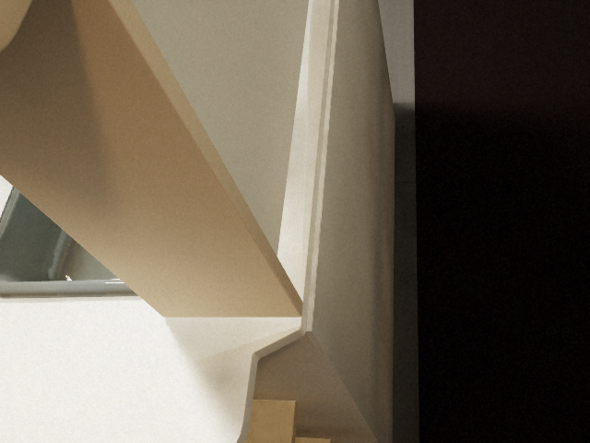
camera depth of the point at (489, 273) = 92.2 cm
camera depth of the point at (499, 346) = 86.0 cm
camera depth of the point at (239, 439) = 33.1 cm
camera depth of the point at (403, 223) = 101.3 cm
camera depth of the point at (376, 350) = 67.3 cm
